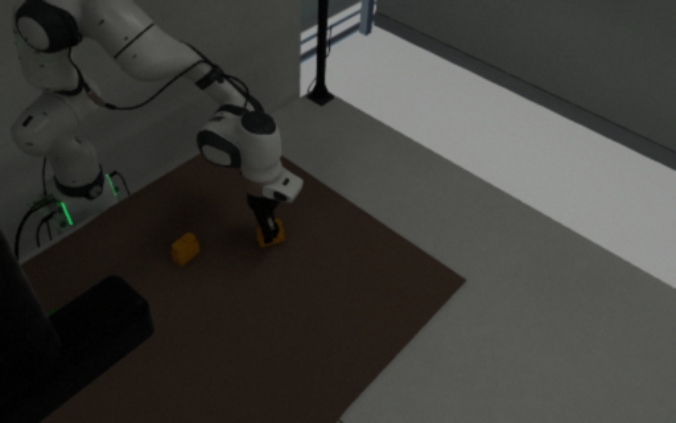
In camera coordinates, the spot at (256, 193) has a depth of 1.31 m.
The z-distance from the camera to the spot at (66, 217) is 1.66 m.
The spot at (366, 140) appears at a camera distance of 1.79 m.
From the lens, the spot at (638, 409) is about 1.25 m away.
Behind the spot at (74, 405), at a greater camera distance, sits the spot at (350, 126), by 0.64 m.
